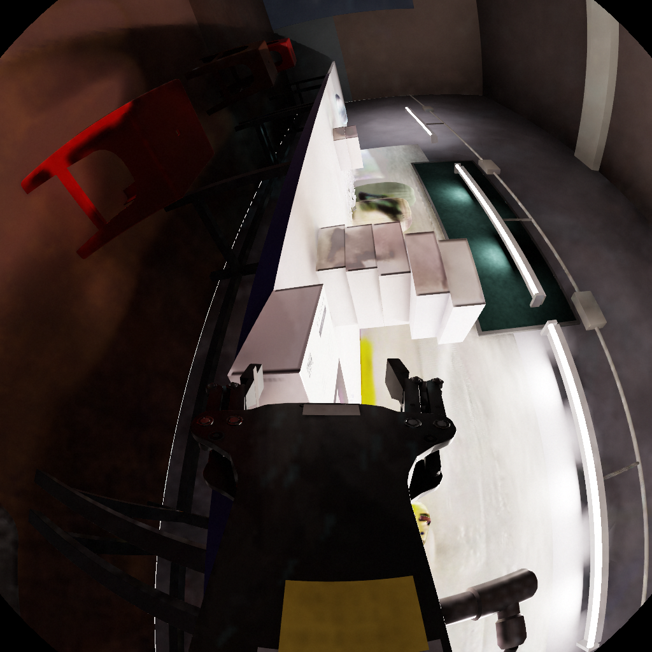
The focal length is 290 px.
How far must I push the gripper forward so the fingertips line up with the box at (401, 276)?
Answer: Roughly 282 mm.
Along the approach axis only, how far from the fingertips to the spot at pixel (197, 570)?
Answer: 36 mm or so.
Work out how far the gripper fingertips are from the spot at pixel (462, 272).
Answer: The spot at pixel (462, 272) is 322 mm away.
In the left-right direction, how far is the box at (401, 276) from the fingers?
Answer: Just about 115 mm right.
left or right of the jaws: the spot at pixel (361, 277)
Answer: Right for the spot at pixel (361, 277).
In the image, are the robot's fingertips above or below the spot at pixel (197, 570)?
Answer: The robot's fingertips appear above the spot at pixel (197, 570) in the image.
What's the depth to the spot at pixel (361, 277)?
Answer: 454 mm or so.
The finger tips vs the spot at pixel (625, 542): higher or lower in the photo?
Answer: The finger tips are higher in the photo.
